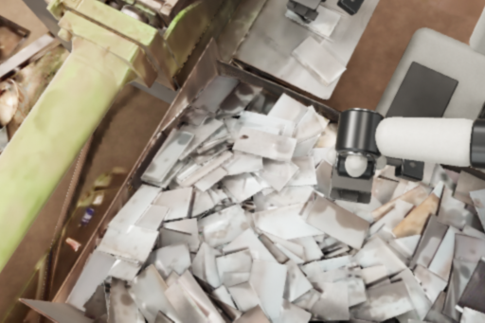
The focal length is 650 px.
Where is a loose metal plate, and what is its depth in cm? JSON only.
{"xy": [327, 218], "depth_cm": 123.3}
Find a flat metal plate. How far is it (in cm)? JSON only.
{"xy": [460, 211], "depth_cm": 124.3}
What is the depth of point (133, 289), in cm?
112.8
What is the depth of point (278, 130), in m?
1.30
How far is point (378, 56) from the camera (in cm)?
218.8
